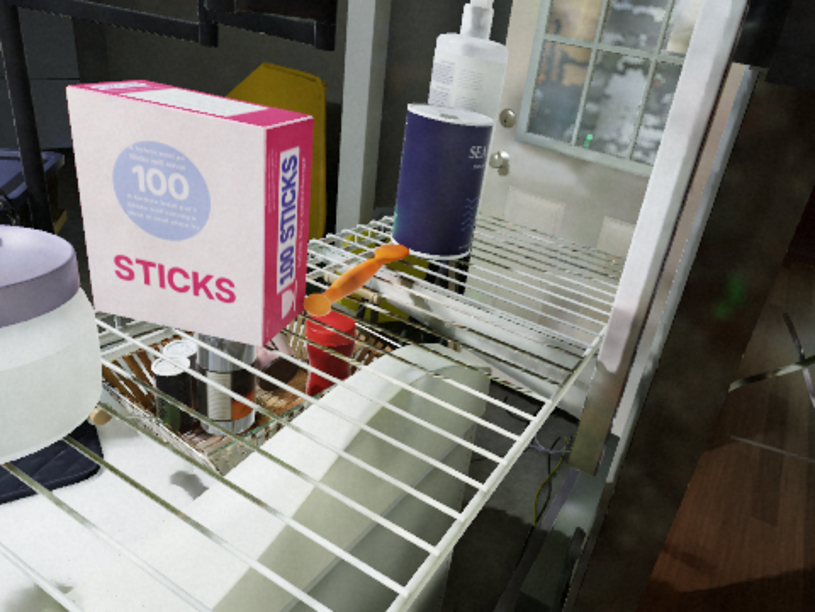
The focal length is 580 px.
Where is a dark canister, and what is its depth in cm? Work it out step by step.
Location: (427, 169)
Opposite edges: (427, 258), (452, 107)
Size in pixels = √((452 - 427)² + (258 - 107)²) = 153 px
True size ≈ 15.4 cm
Distance = focal length × true size / size in pixels = 580 × 15.4 / 153 = 58.4 cm
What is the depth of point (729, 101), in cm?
159.8
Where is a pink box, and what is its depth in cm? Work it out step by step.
Location: (230, 269)
Opposite edges: (179, 327), (190, 90)
Size in pixels = √((190 - 179)² + (327 - 90)²) = 237 px
True size ≈ 15.2 cm
Distance = focal length × true size / size in pixels = 580 × 15.2 / 237 = 37.2 cm
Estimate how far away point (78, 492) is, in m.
0.633
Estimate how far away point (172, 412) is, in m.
0.709
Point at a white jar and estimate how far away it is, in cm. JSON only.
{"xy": [21, 413], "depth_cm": 25.4}
